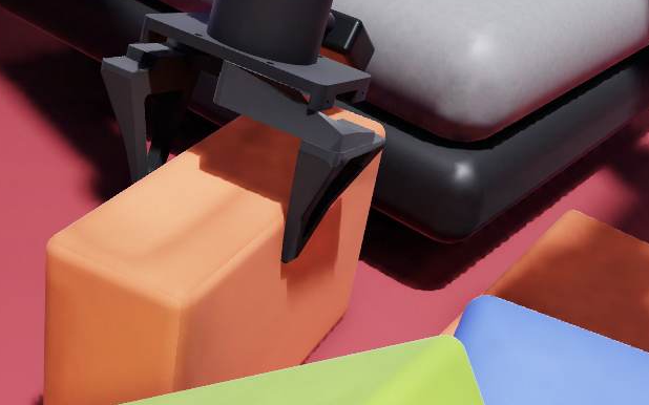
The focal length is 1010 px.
lens-to-pixel 538,285 distance:
62 centimeters
3D dist pixel 349,51 to pixel 170,278:
19 centimeters
camera-to-pixel 349,51 distance:
57 centimeters
distant one of pixel 453,237, pixel 170,278:
pixel 453,237
pixel 154,8 → pixel 538,285 length:
37 centimeters
